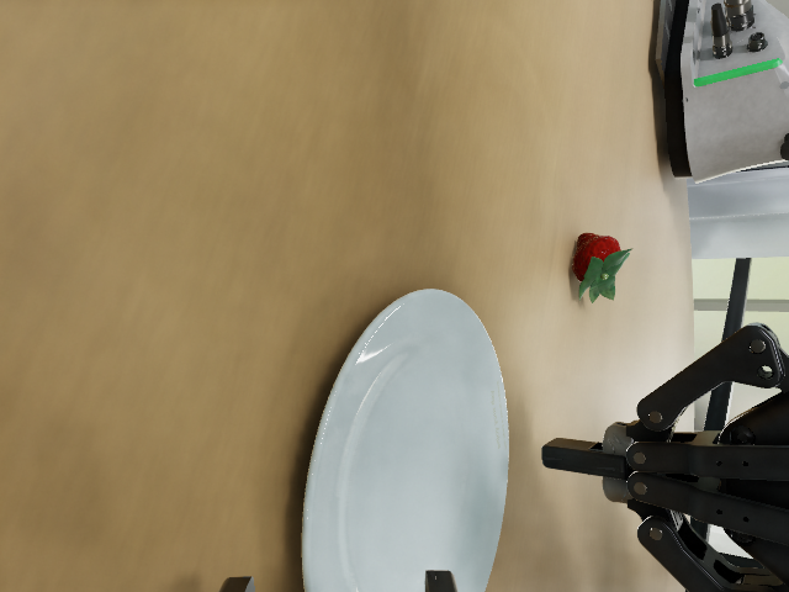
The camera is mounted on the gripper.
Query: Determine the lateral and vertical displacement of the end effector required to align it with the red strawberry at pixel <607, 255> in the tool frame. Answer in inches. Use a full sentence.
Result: The in-plane displacement from the gripper axis to the red strawberry at pixel <607, 255> amounts to 6 in right and 4 in up.
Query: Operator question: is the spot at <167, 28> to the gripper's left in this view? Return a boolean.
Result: true
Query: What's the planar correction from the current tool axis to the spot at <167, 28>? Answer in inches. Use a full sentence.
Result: Aligning the claw with the spot at <167, 28> in gripper coordinates takes 2 in left and 6 in up.
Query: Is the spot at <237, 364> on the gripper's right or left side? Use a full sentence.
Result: Measured against the claw, the spot at <237, 364> lies left.
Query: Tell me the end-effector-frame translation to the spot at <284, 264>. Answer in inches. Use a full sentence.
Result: The TCP reaches the spot at <284, 264> after a tool-frame translation of 1 in left, 3 in up and 2 in forward.
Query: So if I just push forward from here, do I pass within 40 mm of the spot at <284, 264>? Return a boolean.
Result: false
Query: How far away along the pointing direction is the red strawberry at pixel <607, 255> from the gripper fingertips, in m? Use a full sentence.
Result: For the fingertips to be even with the red strawberry at pixel <607, 255>, the arm must advance 0.25 m.
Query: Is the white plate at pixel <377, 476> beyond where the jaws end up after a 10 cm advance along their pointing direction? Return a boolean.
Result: false
